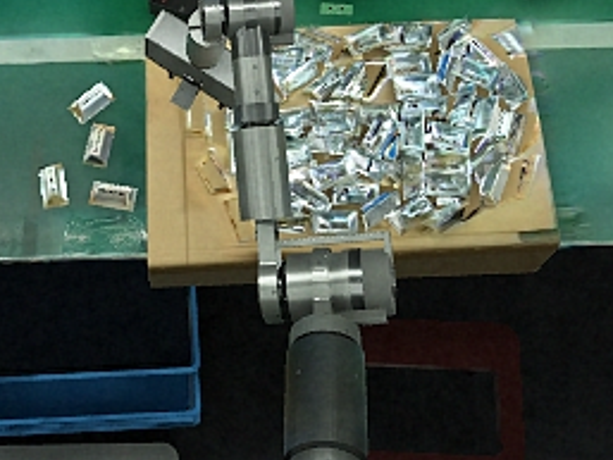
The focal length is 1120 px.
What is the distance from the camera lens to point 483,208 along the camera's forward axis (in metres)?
1.601

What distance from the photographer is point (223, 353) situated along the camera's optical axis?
88.94 inches

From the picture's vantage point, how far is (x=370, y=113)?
1.622 meters

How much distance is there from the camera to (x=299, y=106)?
5.314ft

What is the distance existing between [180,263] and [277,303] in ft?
1.123

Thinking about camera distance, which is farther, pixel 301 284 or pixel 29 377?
pixel 29 377

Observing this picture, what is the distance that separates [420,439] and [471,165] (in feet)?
2.666

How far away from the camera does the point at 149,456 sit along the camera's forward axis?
2.145 meters

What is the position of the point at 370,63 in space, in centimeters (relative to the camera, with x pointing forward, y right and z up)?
(164.9, 9.2, 24.4)

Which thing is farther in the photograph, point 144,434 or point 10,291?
point 144,434

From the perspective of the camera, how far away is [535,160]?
5.341ft

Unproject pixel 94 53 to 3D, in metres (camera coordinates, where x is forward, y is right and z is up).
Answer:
(1.621, -0.312, 0.261)

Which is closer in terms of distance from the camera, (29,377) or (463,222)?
(463,222)

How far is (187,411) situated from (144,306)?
0.661 feet

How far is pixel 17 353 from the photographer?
189.4 centimetres

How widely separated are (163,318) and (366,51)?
61.1 cm

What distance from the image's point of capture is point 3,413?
202.6cm
